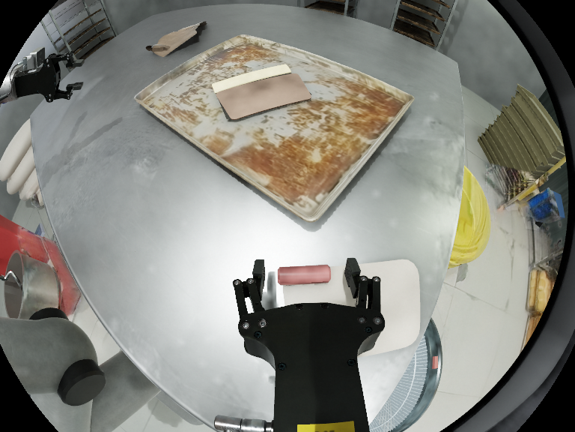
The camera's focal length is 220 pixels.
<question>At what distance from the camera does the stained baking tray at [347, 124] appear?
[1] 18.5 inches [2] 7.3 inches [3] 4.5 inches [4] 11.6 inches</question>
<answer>4</answer>
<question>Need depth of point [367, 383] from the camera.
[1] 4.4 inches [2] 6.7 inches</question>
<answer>2</answer>
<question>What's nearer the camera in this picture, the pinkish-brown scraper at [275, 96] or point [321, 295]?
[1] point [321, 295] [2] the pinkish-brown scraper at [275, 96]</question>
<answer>1</answer>
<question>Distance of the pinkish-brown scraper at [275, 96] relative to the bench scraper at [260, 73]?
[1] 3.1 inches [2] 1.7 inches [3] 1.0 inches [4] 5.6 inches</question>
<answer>1</answer>
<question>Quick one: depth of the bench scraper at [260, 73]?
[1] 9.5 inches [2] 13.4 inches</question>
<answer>2</answer>
